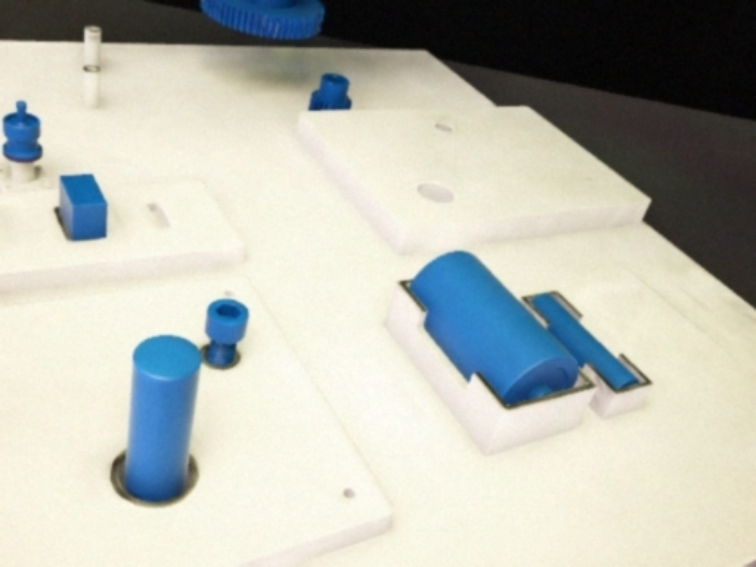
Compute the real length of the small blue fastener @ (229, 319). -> 21 millimeters
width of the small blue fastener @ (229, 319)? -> 12 millimeters
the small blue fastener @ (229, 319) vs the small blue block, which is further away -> the small blue block
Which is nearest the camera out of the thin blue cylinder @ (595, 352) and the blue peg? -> the blue peg
